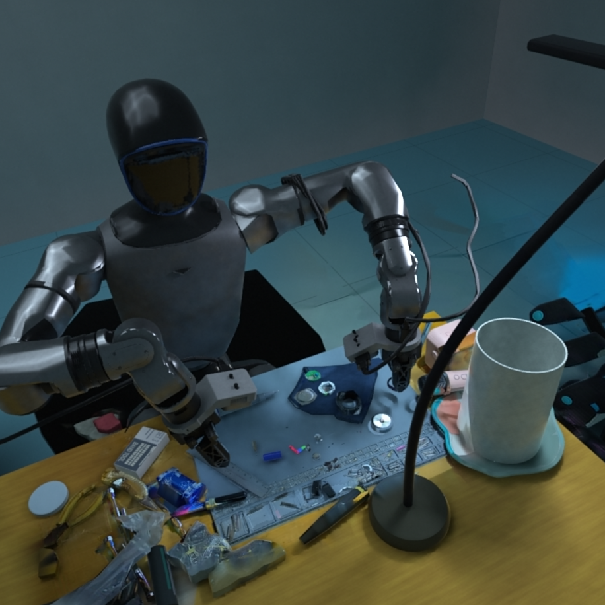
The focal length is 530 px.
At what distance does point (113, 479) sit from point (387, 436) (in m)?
0.423

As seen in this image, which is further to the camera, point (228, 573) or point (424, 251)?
point (424, 251)

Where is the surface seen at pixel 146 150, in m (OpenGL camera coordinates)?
(-0.175, 0.170, -0.591)

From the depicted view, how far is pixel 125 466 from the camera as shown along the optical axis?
0.803 metres

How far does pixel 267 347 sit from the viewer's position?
1474mm

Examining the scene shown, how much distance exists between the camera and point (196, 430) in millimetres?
666

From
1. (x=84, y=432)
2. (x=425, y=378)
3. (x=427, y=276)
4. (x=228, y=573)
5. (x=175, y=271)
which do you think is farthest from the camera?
(x=84, y=432)

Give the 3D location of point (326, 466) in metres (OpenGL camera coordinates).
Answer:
(0.037, -0.250, -0.802)

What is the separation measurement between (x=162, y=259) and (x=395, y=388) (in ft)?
1.371

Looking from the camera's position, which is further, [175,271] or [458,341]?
[175,271]

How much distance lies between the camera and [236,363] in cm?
107.9

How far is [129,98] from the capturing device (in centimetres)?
60.2

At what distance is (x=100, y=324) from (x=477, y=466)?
1.227 meters

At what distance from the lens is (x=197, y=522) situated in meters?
0.734

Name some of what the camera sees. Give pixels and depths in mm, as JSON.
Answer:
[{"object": "desk lamp", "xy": [423, 522], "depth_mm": 699}, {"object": "speckled blue container", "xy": [181, 488], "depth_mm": 760}, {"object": "translucent plastic bag", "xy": [267, 557], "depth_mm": 684}, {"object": "black cylinder", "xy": [164, 571], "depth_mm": 666}, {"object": "dark navy cloth", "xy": [351, 378], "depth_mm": 937}, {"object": "large tapered container", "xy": [488, 424], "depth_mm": 751}]

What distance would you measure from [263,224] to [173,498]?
0.423 meters

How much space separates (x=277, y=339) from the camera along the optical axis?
149.9 cm

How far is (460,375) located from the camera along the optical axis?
2.837ft
